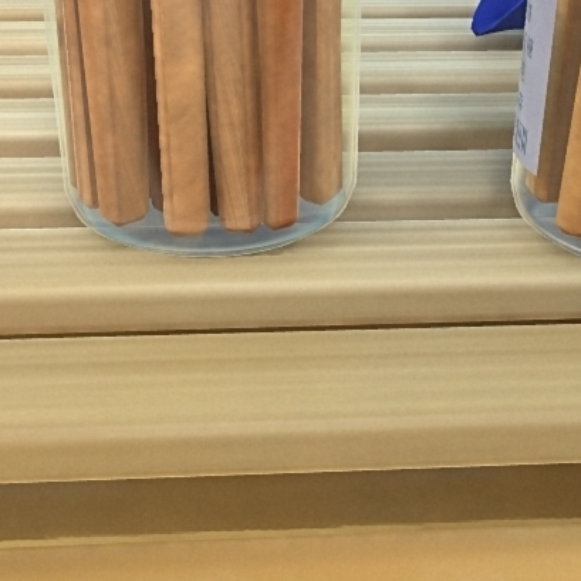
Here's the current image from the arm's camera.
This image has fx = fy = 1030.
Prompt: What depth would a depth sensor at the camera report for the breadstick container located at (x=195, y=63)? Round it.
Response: 15 centimetres

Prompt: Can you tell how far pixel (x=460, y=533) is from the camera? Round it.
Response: 14 centimetres

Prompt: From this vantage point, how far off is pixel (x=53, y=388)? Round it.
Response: 14 centimetres

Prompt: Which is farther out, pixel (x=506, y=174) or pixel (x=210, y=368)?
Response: pixel (x=506, y=174)

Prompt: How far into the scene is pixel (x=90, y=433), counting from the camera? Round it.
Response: 13 centimetres

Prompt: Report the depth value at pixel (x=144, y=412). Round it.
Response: 14 centimetres

